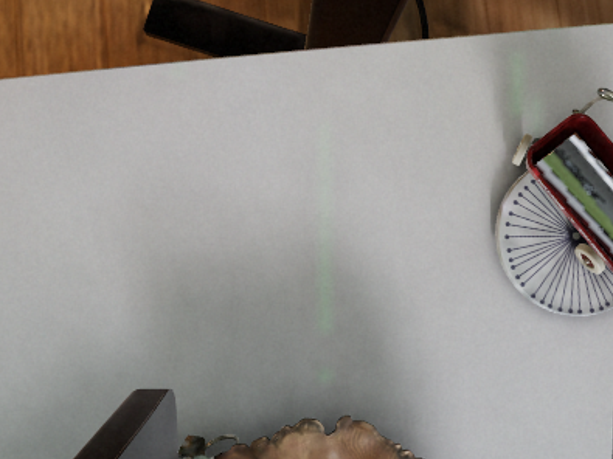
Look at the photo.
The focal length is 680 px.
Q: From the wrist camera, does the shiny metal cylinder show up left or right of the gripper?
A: right
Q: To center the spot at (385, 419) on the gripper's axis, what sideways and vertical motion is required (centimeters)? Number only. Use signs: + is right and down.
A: 2.2, 11.8
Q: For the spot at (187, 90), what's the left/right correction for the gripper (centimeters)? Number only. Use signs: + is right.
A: -10.6
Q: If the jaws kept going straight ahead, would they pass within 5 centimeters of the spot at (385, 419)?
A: No
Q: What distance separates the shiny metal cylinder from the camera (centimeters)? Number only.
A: 38.8
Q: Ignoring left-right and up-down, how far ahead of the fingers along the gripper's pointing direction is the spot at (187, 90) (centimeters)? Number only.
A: 32.6
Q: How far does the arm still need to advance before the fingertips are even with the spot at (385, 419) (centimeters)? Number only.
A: 29.7
